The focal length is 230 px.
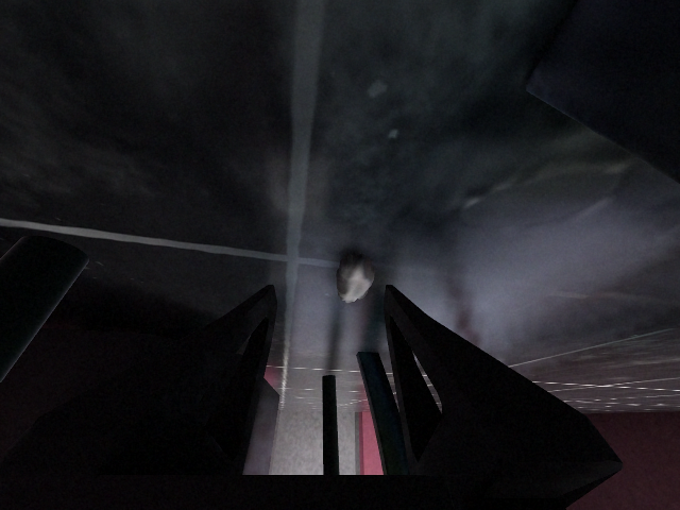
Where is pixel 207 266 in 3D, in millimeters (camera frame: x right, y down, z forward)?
(-93, 8, 163)

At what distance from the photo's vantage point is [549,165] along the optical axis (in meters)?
0.095

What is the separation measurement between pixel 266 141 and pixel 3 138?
103mm

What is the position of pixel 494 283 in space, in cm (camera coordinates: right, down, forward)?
(11.7, 2.1, 17.4)

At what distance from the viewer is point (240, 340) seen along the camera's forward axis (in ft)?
0.250

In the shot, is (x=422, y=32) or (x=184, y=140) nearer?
(x=422, y=32)

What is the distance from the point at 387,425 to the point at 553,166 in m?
0.332

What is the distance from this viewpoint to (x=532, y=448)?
36 millimetres

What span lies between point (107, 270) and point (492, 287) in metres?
0.291

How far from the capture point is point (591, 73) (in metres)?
0.057

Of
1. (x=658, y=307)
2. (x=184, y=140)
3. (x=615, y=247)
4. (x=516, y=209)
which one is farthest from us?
(x=658, y=307)

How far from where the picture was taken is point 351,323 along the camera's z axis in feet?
0.830

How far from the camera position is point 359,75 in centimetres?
7.2

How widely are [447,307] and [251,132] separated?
8.11 inches

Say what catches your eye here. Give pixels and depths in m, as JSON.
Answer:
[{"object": "plaster chunk", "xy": [354, 284], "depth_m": 0.159}]

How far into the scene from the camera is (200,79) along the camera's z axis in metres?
0.073

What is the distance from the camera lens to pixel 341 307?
8.59 inches
